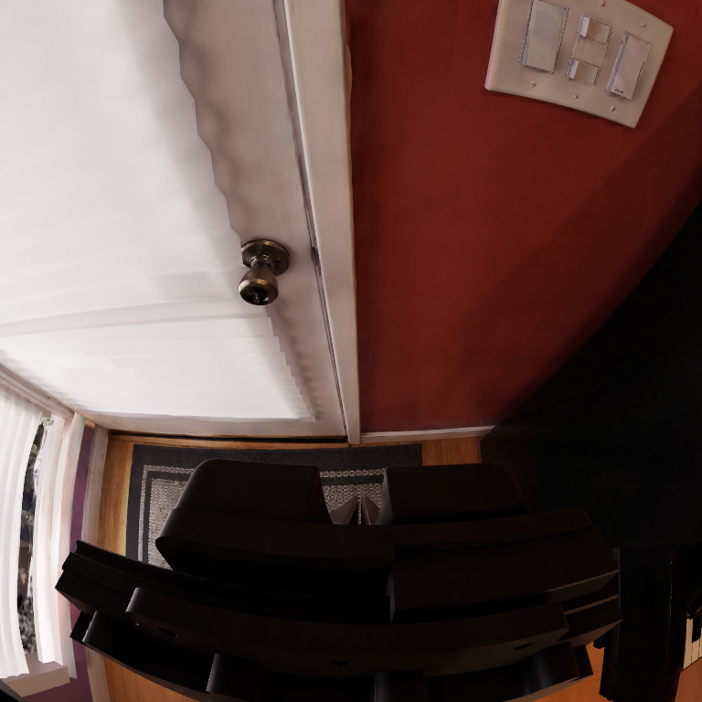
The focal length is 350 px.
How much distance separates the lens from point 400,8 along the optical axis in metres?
0.162

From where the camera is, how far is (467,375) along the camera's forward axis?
0.731 metres

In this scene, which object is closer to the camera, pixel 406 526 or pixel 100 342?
pixel 406 526

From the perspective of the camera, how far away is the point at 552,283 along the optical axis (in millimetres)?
447

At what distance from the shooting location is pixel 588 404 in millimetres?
512

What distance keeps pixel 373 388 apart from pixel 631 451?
1.805 ft

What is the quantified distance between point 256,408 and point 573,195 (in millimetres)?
797

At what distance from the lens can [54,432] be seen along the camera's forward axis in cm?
92.5

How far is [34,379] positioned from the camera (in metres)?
0.727

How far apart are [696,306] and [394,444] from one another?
102.4 centimetres

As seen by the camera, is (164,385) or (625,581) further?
(164,385)

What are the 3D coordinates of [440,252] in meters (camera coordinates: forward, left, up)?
(0.403, -0.109, 0.120)

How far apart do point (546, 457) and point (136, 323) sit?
2.775 feet

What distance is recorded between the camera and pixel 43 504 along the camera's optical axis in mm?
793

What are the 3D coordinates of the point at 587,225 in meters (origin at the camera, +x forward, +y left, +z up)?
(0.341, -0.294, 0.156)

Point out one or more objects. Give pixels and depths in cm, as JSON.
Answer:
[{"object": "switch plate", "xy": [561, 93], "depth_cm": 20.0}, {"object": "light switch", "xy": [544, 42], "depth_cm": 16.1}]

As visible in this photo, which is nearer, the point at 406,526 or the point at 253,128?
the point at 406,526

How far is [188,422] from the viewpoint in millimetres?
1027
